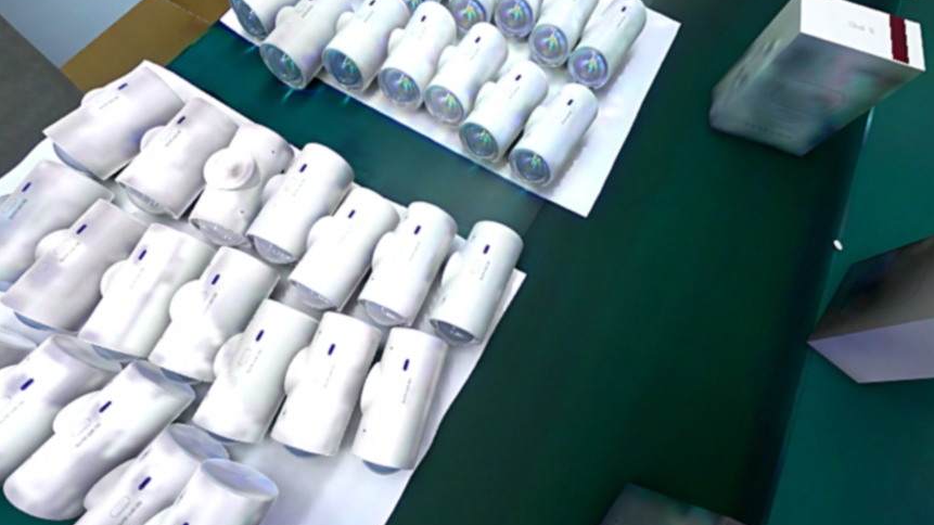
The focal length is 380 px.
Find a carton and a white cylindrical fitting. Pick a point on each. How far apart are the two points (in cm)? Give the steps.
Carton: pixel (822, 52), depth ≈ 33.7 cm
White cylindrical fitting: pixel (345, 58), depth ≈ 36.2 cm
Difference in the image plane ≈ 42.8 cm
Depth difference = 36.2 − 33.7 = 2.5 cm
Distance = √(difference in the image plane² + depth difference²) = √(42.8² + 2.5²) = 42.9 cm
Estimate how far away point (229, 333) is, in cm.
28.5
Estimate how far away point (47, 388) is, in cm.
25.5
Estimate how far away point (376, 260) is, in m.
0.312
